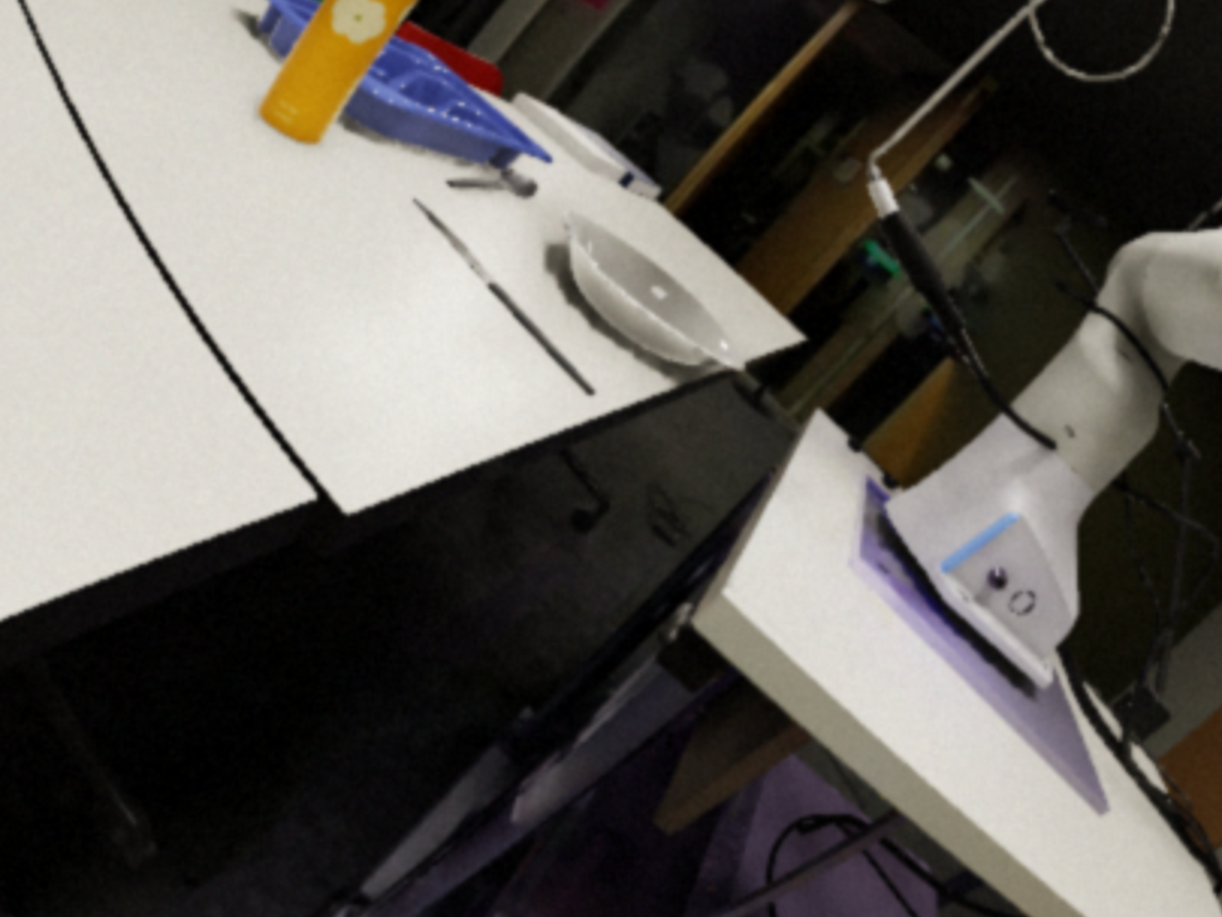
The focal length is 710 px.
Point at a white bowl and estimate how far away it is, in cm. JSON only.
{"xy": [595, 272], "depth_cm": 55.0}
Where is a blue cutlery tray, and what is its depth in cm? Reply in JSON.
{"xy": [390, 113], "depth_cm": 53.5}
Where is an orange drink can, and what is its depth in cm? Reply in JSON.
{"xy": [342, 34], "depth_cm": 37.1}
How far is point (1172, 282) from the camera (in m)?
0.450
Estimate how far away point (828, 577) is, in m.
0.445
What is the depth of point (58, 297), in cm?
17.1
